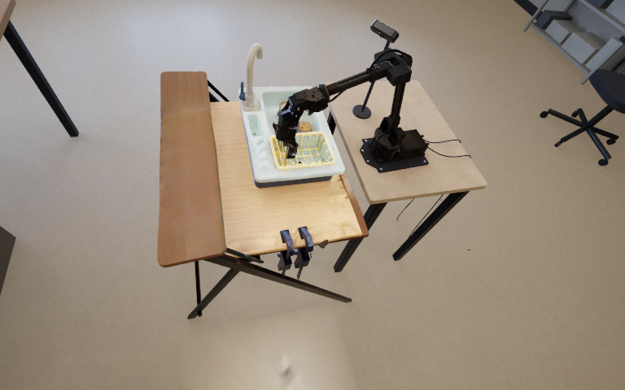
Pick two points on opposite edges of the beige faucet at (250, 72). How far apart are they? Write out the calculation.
Real size ≈ 18.4 cm
Edges: (245, 105), (256, 43)
Size in pixels = √((256 - 245)² + (105 - 43)²) = 63 px
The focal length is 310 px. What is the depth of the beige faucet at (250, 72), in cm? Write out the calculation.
Distance from the camera = focal length · real size / size in pixels = 310 · 18.4 / 63 = 90.5 cm
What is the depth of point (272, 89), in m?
1.055
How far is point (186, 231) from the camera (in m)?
0.706
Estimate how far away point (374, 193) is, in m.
1.005
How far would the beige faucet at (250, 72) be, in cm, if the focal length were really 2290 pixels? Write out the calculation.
Distance from the camera = focal length · real size / size in pixels = 2290 · 18.4 / 63 = 668.8 cm
